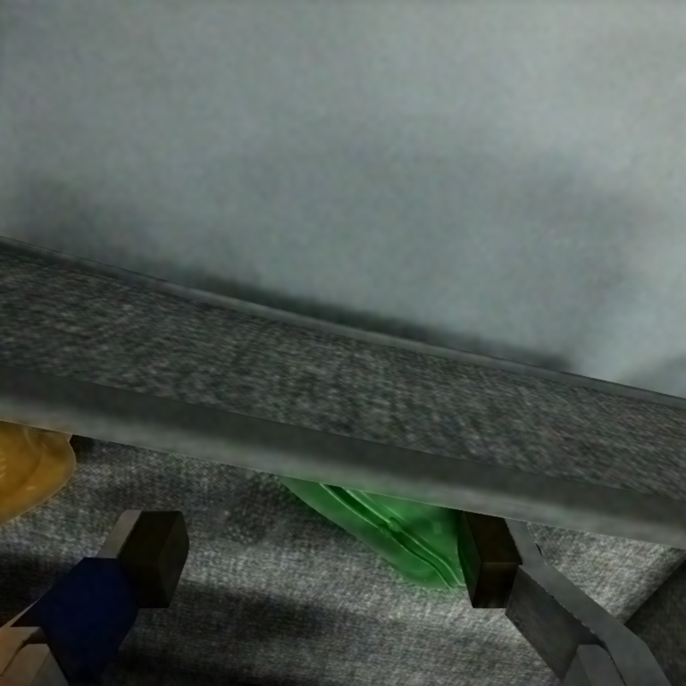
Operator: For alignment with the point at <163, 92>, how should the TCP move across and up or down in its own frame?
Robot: Left: 6.7 cm / up: 11.2 cm.
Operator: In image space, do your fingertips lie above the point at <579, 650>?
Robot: Yes.
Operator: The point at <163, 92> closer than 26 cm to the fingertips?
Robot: Yes.
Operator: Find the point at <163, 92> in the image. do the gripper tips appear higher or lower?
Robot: Lower.
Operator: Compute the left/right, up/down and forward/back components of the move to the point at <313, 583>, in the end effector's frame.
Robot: Left: 0.5 cm / down: 5.1 cm / forward: 1.7 cm.
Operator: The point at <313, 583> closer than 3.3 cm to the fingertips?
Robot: No.
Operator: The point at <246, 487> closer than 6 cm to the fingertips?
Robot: Yes.
